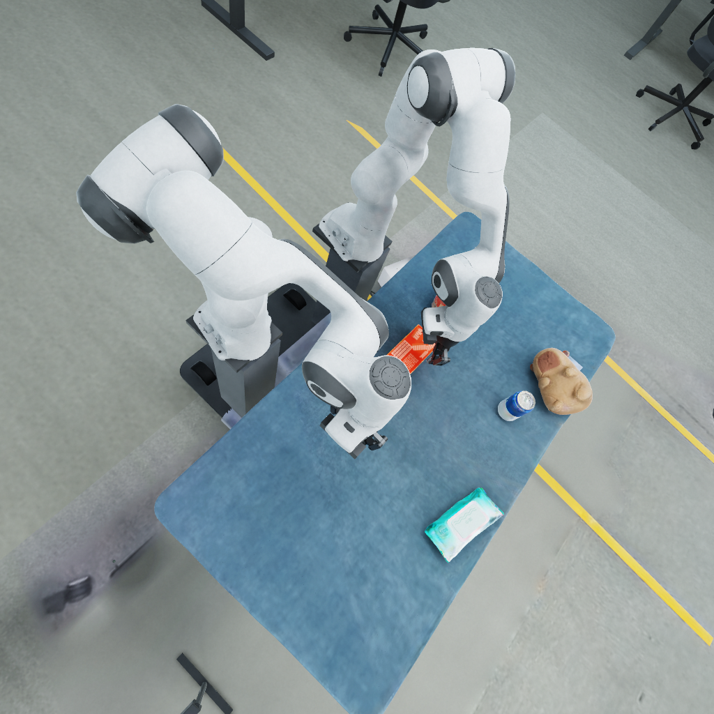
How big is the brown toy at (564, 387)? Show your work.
Physical size ≈ 20.6 cm
Edges: (548, 347), (575, 413)
Size in the image = √((575 − 548)² + (413 − 347)²) = 71 px
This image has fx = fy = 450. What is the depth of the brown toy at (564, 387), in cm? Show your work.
Distance from the camera = focal length × physical size / size in the image = 450 × 20.6 / 71 = 130.6 cm
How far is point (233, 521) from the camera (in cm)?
109.0
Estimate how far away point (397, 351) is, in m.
1.304
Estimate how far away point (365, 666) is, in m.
1.031
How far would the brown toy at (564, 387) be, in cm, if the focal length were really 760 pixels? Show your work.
Distance from the camera = focal length × physical size / size in the image = 760 × 20.6 / 71 = 220.5 cm
